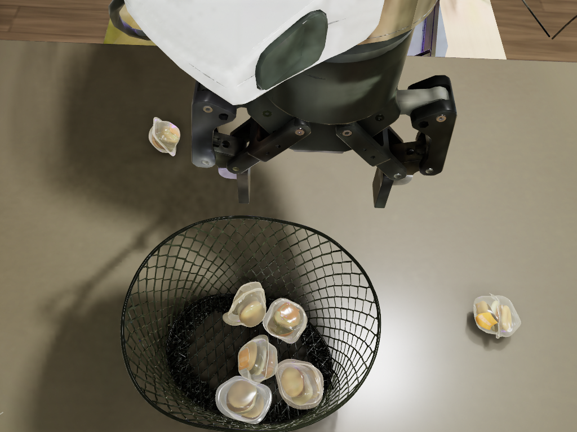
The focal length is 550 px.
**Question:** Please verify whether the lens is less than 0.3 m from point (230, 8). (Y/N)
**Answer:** Y

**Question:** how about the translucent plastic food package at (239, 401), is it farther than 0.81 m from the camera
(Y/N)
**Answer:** N

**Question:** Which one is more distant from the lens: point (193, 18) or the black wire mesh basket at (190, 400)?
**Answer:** black wire mesh basket at (190, 400)

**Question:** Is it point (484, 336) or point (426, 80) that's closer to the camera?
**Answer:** point (426, 80)

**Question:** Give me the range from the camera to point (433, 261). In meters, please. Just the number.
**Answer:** 0.578

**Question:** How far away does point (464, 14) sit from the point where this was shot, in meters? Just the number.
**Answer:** 0.991

